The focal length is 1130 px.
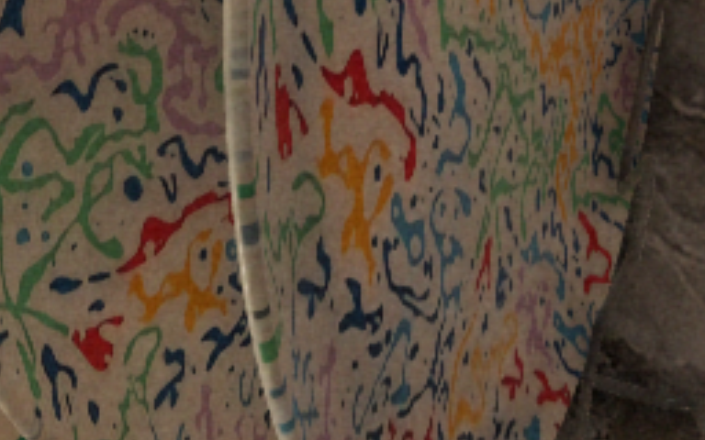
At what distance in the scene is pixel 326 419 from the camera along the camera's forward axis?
172mm

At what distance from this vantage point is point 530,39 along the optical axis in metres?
0.252

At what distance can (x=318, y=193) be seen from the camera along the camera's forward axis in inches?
6.55

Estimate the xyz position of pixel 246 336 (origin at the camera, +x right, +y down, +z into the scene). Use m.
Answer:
(-0.024, 0.027, 0.258)

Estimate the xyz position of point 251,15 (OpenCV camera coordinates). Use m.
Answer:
(-0.011, -0.023, 0.126)

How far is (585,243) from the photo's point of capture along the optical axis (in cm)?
32.0

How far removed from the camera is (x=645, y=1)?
33.7 cm

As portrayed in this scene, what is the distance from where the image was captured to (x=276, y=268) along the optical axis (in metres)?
0.147

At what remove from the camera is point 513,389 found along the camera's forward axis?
27.7cm

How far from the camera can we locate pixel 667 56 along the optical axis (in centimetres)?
34.9

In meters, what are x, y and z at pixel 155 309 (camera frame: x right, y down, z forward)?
(-0.039, 0.018, 0.222)

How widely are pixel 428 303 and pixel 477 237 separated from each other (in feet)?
0.090

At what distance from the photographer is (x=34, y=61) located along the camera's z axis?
17.8 centimetres
